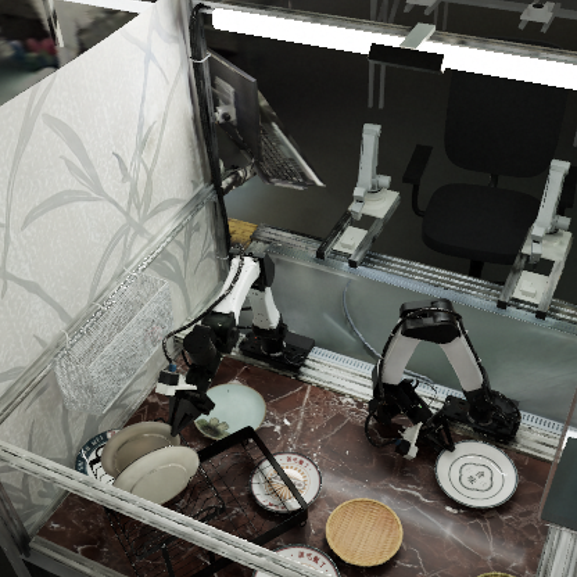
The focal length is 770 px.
Q1. Estimate the distance between the camera and the white mesh basket at pixel (x=162, y=314). Tell me briefly.
A1. 198 cm from the camera.

Q2. Estimate the distance between the camera and the spot at pixel (x=430, y=519). Tell me briefly.
A2. 182 cm from the camera.

Q3. Estimate the distance between the camera and the white plate at pixel (x=466, y=483). Tell me briefly.
A3. 188 cm from the camera.

Q4. Estimate the distance between the camera and the black dish rack at pixel (x=225, y=441). Tell me briefly.
A4. 193 cm from the camera.

Q5. Estimate the distance between the camera and the woven round plate at pixel (x=364, y=524). Tell me briefly.
A5. 180 cm from the camera.

Q6. Estimate the distance between the camera and the spot at pixel (x=285, y=441). Tell me briefly.
A6. 201 cm from the camera.

